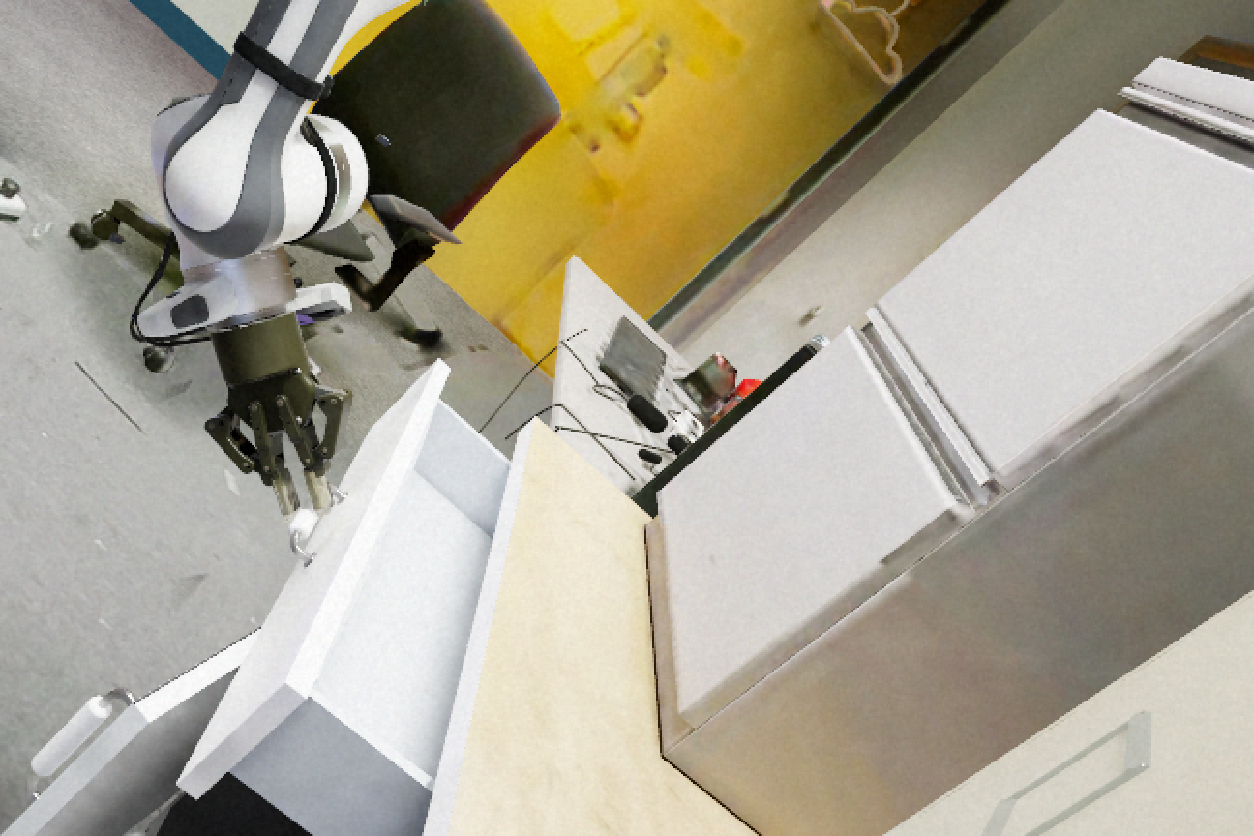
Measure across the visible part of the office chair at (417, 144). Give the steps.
True size ≈ 43.2 cm
Endpoints: (350, 60), (470, 210)
Apparent size = √((470 − 350)² + (210 − 60)²) = 192 px
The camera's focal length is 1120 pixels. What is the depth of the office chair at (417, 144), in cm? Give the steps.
Distance from the camera = focal length × true size / apparent size = 1120 × 43.2 / 192 = 252.0 cm
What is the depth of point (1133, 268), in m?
0.829
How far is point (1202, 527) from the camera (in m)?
0.799
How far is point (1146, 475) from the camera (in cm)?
78.5
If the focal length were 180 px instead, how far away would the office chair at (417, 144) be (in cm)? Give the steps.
Distance from the camera = focal length × true size / apparent size = 180 × 43.2 / 192 = 40.5 cm
